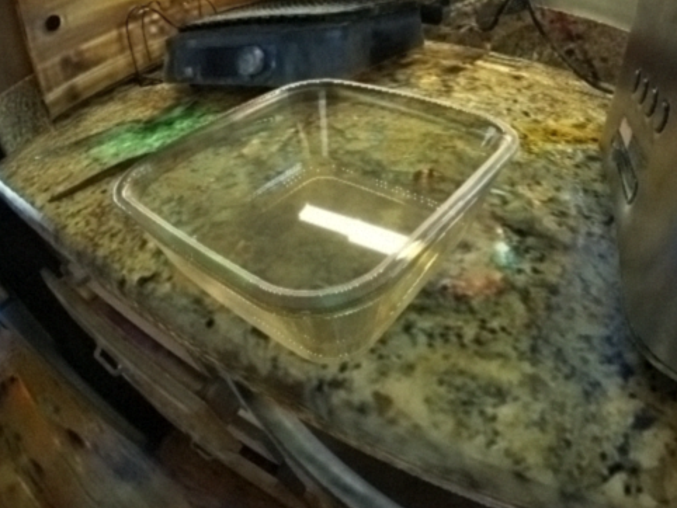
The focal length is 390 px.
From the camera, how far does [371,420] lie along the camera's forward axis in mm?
140

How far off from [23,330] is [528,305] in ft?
2.819

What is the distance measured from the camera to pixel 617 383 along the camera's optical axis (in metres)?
0.133

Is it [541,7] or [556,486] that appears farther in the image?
[541,7]

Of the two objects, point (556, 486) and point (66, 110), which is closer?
point (556, 486)

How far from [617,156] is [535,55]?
45.6cm

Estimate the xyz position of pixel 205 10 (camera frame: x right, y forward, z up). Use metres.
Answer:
(-0.294, 0.683, 0.506)

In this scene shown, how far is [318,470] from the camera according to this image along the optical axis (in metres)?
0.215

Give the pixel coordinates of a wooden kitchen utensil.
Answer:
(97, 80)

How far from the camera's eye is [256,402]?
25.5 centimetres

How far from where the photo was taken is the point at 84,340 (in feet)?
2.451

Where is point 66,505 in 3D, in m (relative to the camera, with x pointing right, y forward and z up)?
(-0.937, 0.874, -0.746)

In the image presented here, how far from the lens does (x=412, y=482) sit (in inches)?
13.02

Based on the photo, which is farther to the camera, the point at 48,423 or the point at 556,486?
the point at 48,423

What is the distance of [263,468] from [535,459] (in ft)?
2.096

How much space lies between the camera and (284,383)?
0.157m

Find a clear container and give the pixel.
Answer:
(336, 174)

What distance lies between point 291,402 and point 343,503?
0.322 feet

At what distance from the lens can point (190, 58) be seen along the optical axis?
1.384ft
